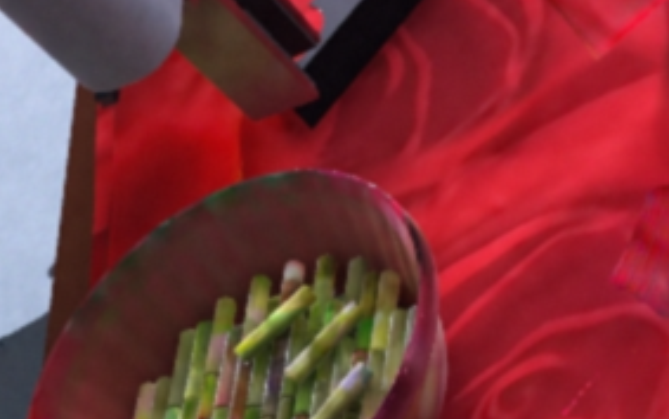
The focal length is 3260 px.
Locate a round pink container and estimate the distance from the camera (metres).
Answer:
[315,223], 1.249 metres

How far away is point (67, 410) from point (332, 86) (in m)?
0.181

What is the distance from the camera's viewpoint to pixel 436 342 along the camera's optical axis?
3.855 feet

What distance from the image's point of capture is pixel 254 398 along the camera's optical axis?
1.225 m

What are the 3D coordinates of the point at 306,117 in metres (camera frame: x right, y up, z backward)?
(-0.012, 0.037, -1.326)

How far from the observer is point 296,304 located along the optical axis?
1.234 metres

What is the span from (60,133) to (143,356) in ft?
1.669

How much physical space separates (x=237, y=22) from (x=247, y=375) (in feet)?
0.441

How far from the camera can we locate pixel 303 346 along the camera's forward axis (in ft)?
4.039

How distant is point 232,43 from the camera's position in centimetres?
122.3

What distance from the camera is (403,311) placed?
120.9 centimetres

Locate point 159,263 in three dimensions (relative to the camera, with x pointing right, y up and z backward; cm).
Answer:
(-6.8, -2.1, -126.8)

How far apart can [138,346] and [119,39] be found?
0.178m

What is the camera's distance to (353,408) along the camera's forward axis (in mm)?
1192

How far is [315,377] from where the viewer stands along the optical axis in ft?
3.993

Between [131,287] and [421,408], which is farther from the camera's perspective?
[131,287]
